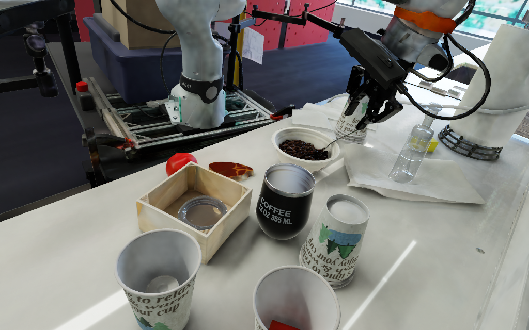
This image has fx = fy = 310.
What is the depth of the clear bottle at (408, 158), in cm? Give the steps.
Real size: about 5.2 cm
Opposite edges: (399, 154), (420, 164)
Apparent size = sqrt((420 - 399)^2 + (164 - 154)^2) = 23 px
Distance = focal length * real size / apparent size = 310 * 5.2 / 23 = 70.1 cm
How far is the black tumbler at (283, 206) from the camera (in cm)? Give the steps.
Real size: about 12.5 cm
Opposite edges: (277, 239), (292, 163)
Apparent size = sqrt((292 - 277)^2 + (239 - 163)^2) = 77 px
Distance = focal length * real size / apparent size = 310 * 12.5 / 77 = 50.3 cm
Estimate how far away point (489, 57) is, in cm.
79.2
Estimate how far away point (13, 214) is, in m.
1.578
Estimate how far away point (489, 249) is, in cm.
57.4
